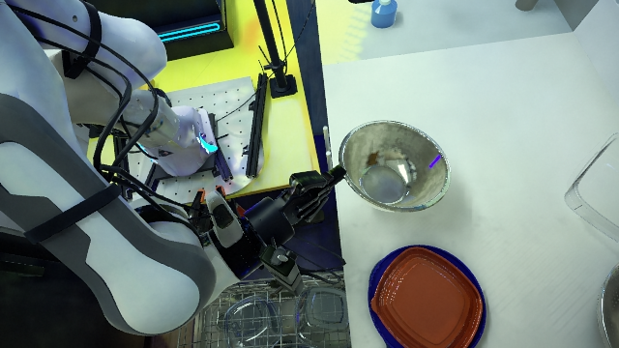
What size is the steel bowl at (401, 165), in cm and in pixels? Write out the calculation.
True span ≈ 18.4 cm
Opposite edges: (342, 166), (449, 166)
Span in the image = 449 - 342 = 107 px
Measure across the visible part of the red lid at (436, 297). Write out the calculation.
True span ≈ 16.4 cm
Opposite edges: (395, 338), (462, 272)
Span in the image = √((462 - 395)² + (338 - 272)²) = 94 px
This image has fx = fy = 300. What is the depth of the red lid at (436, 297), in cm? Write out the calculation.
Distance = focal length × true span / span in the image = 300 × 16.4 / 94 = 52.3 cm
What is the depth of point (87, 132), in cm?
139.2
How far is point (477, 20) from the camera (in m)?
0.80
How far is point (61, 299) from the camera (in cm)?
98.1
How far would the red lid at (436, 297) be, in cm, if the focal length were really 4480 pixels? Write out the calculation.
Distance = focal length × true span / span in the image = 4480 × 16.4 / 94 = 781.6 cm
